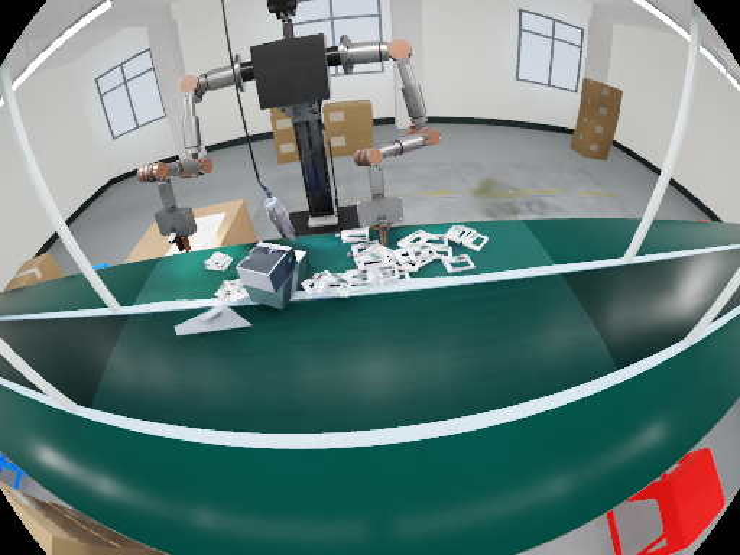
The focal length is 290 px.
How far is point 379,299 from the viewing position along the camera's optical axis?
2.731 ft

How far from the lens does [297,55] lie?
85.4 centimetres

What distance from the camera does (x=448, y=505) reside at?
1.400 feet

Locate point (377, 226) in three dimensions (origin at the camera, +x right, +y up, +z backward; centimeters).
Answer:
(2.6, 16.8, -94.9)

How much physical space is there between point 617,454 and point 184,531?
97.6 centimetres

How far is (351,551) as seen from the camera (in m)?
0.370

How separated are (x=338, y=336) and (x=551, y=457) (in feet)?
1.958

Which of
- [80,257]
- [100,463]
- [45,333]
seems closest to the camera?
[100,463]

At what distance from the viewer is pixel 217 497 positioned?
0.435 meters

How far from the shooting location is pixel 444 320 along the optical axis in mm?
765

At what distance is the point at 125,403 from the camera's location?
1.900 feet

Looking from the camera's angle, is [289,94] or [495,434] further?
[289,94]

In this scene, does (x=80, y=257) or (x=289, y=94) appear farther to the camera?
(x=289, y=94)

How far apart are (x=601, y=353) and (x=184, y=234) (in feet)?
4.297

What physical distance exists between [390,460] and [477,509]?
0.674 ft

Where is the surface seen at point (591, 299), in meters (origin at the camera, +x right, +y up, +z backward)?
(0.723, -0.073, -0.764)

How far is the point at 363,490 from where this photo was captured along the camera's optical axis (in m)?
0.463
